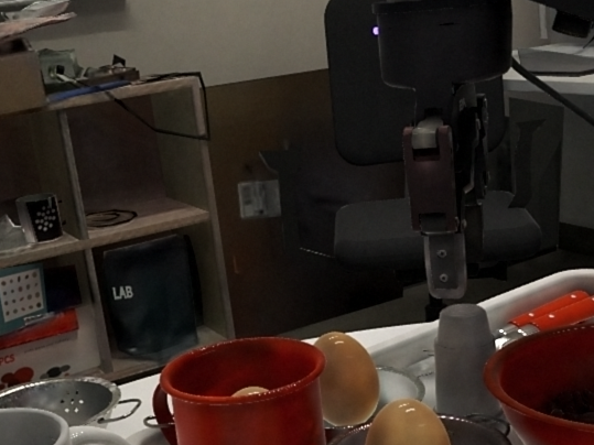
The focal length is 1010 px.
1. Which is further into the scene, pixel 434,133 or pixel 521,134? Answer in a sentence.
The more distant is pixel 521,134.
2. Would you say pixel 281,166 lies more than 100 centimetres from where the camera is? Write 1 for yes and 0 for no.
1
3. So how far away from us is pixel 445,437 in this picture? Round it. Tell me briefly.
Close to 50 centimetres.
